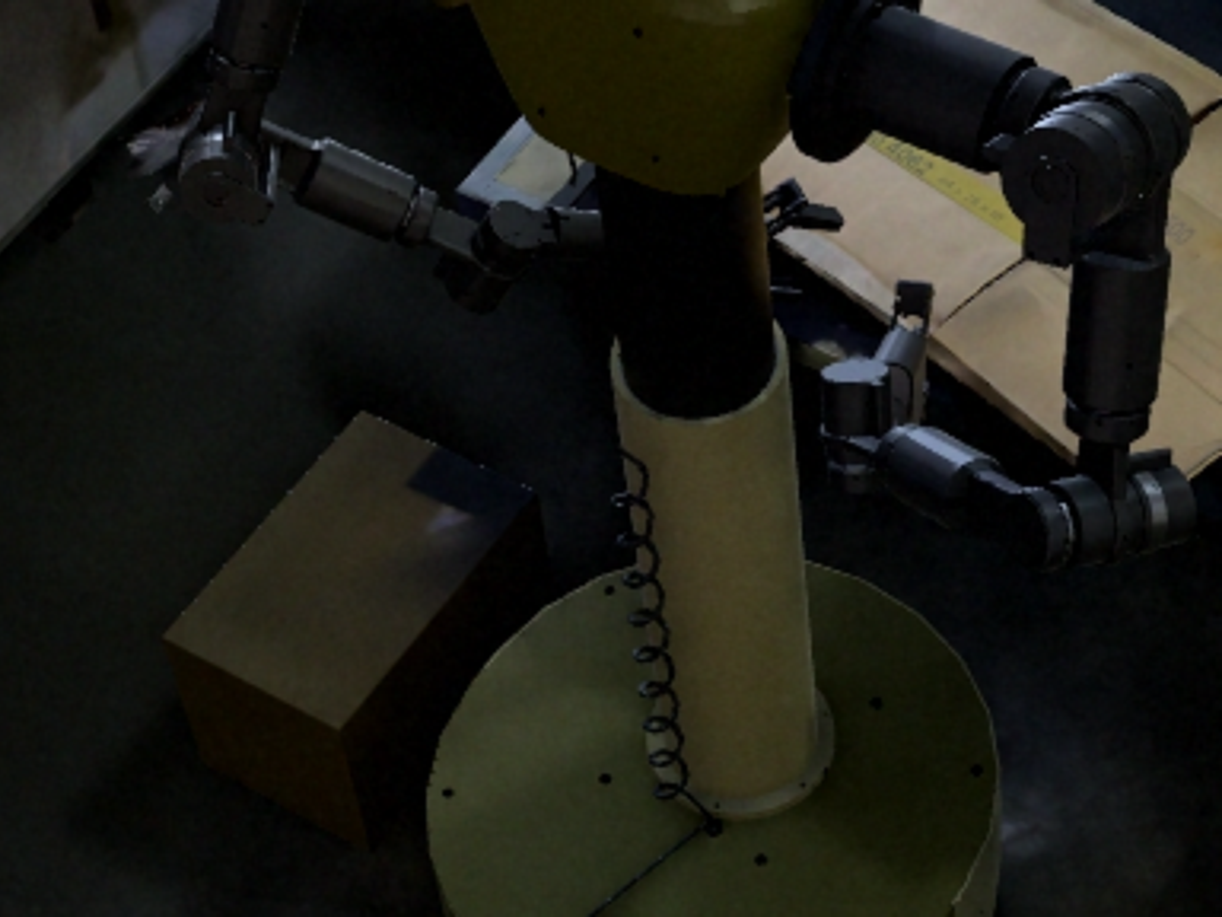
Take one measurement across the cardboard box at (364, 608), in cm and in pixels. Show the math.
True size ≈ 44.9 cm
Endpoints: (244, 783), (467, 462)
Apparent size = √((467 - 244)² + (783 - 462)²) = 391 px
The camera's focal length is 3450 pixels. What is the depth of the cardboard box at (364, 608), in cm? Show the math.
Distance from the camera = focal length × true size / apparent size = 3450 × 44.9 / 391 = 396.2 cm
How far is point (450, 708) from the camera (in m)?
3.933
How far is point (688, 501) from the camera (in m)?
3.091
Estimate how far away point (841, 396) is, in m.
2.891
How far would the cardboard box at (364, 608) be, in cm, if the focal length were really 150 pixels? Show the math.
Distance from the camera = focal length × true size / apparent size = 150 × 44.9 / 391 = 17.2 cm
